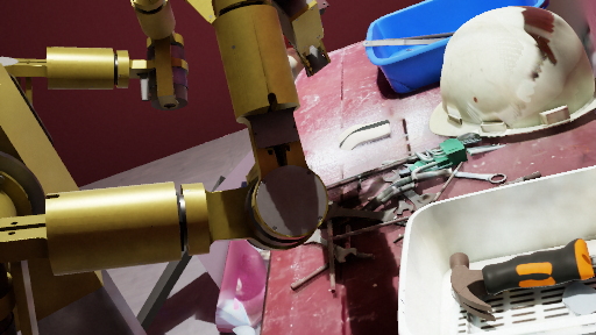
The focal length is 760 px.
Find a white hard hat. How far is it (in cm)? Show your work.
Position in the image: (546, 71)
Edge pixels: (441, 72), (592, 72)
Size in the image = 592 − 441 = 151 px
Actual size ≈ 22.7 cm
Distance from the camera = focal length × actual size / size in the image = 760 × 22.7 / 151 = 114.3 cm
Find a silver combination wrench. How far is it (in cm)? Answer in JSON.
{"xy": [472, 176], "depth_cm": 111.0}
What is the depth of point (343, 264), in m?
1.055
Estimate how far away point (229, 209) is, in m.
0.788
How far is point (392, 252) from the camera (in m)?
1.035
